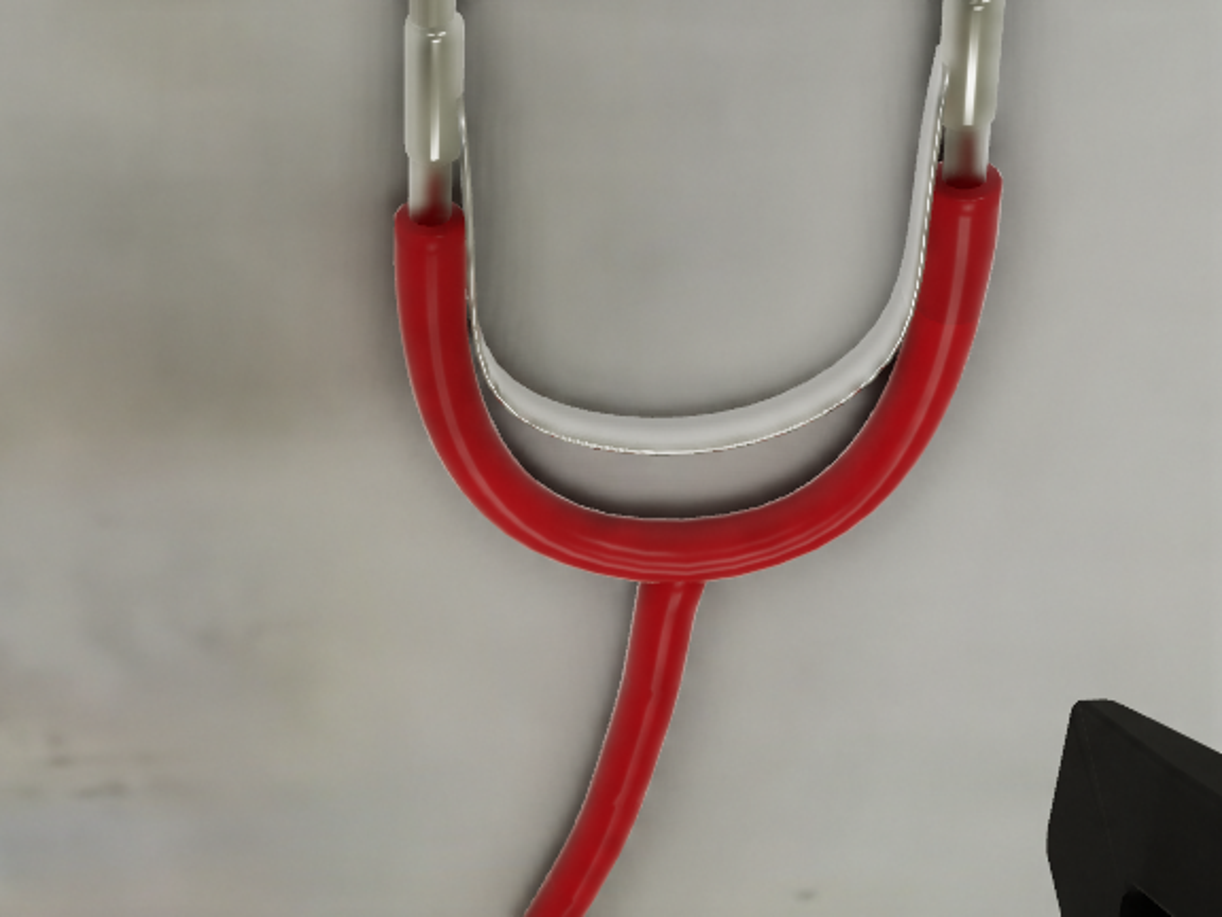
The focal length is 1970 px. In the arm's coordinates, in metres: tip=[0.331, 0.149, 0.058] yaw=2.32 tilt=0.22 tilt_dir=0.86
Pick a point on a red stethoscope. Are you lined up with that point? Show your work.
Red stethoscope: pixel (429, 293)
Spot straight below the gripper: (425, 119)
Error right in the picture: about 0.001 m
Error up in the picture: about -0.023 m
Picture right, in the arm's axes = (cos(yaw), sin(yaw)) = (cos(2.32), sin(2.32)) = (-0.681, 0.732)
Picture up, in the arm's axes = (-sin(yaw), cos(yaw)) = (-0.732, -0.681)
Move = error right * picture right + error up * picture up = 0.001 * (-0.681, 0.732) + (-0.023) * (-0.732, -0.681) = (0.016, 0.016) m
New position = tip + move = (0.331, 0.149) + (0.016, 0.016) = (0.347, 0.165) m
Length of the move = sqrt(0.016^2 + 0.016^2) = 0.023 m
Lined up (within 0.02 m)? 0.023 >= 0.02, so no
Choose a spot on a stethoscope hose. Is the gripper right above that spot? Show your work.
Stethoscope hose: pixel (646, 727)
Spot straight below the gripper: (425, 119)
Error right in the picture: about 0.033 m
Error up in the picture: about -0.100 m
Picture right, in the arm's axes = (cos(yaw), sin(yaw)) = (cos(2.32), sin(2.32)) = (-0.681, 0.732)
Picture up, in the arm's axes = (-sin(yaw), cos(yaw)) = (-0.732, -0.681)
Move = error right * picture right + error up * picture up = 0.033 * (-0.681, 0.732) + (-0.100) * (-0.732, -0.681) = (0.051, 0.092) m
New position = tip + move = (0.331, 0.149) + (0.051, 0.092) = (0.382, 0.241) m
Length of the move = sqrt(0.051^2 + 0.092^2) = 0.105 m
Lined up (within 0.02 m)? 0.105 >= 0.02, so no
